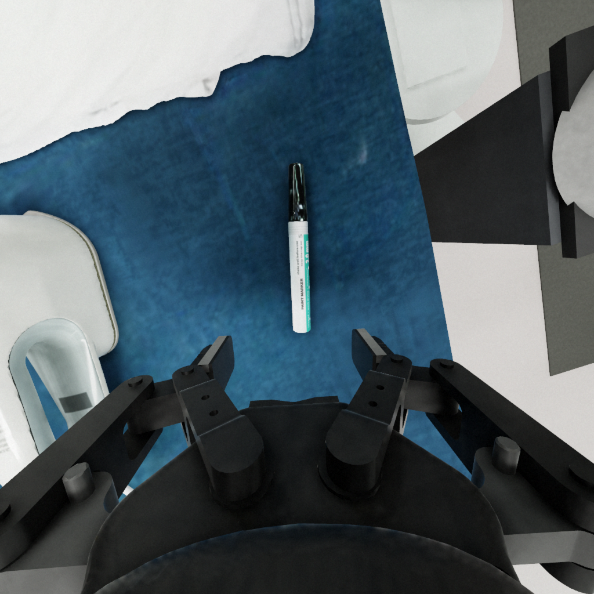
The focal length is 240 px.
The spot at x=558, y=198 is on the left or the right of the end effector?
Right, that's it.

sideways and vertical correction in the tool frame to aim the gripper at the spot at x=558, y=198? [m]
Move 0.238 meters to the right and 0.100 meters up.

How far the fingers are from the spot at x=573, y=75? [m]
Approximately 0.291 meters.

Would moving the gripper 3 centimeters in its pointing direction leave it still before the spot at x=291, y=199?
Yes

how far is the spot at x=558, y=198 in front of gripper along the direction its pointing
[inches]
Looks like 3.2 inches.

